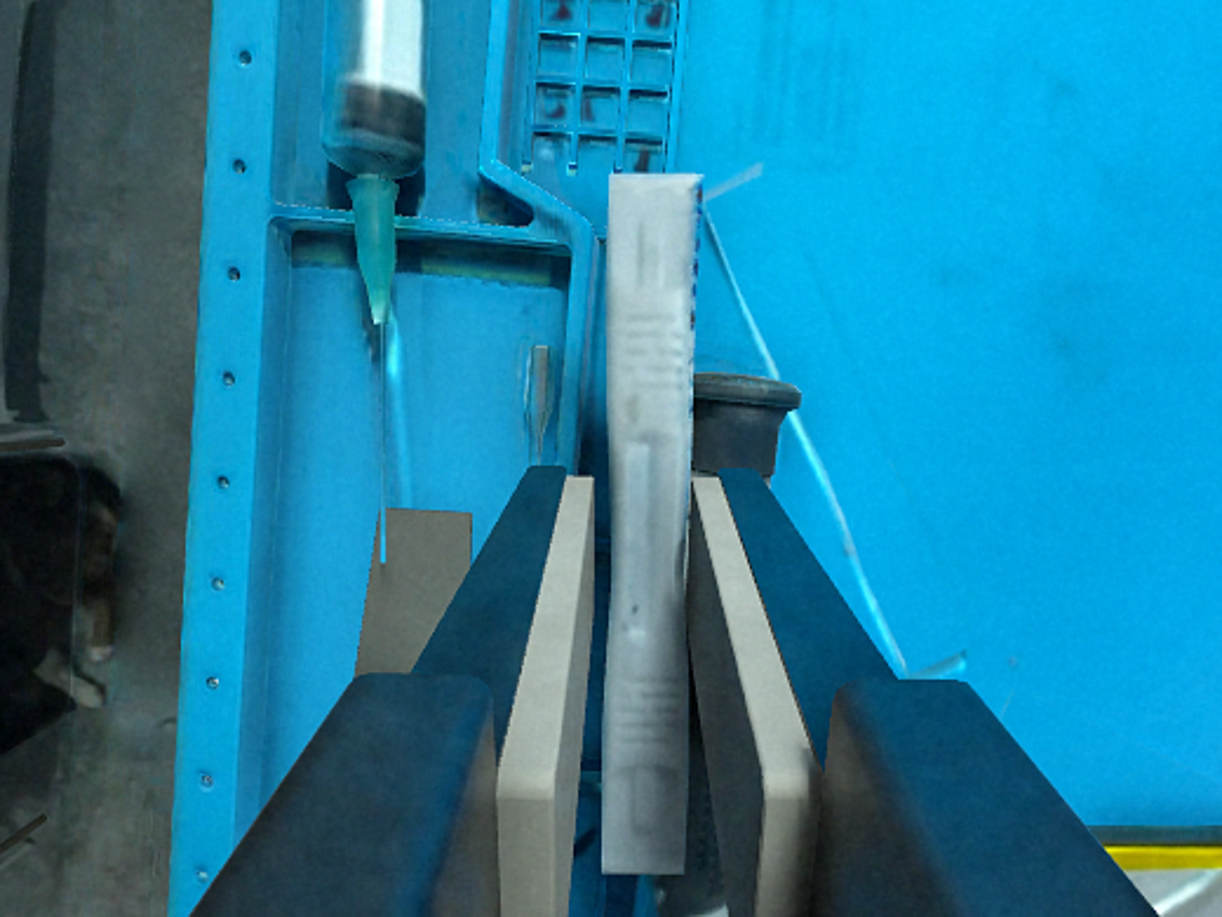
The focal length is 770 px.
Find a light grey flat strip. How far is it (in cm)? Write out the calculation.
Location: (652, 339)
Opposite edges: (638, 874), (655, 174)
Size in the image = √((655 - 638)² + (874 - 174)²) = 700 px
Physical size ≈ 7.9 cm
Depth = focal length × physical size / size in the image = 770 × 7.9 / 700 = 8.7 cm
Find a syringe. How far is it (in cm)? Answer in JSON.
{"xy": [386, 104], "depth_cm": 10.3}
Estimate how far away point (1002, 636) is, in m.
0.122
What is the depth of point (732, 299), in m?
0.118
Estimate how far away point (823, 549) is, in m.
0.121
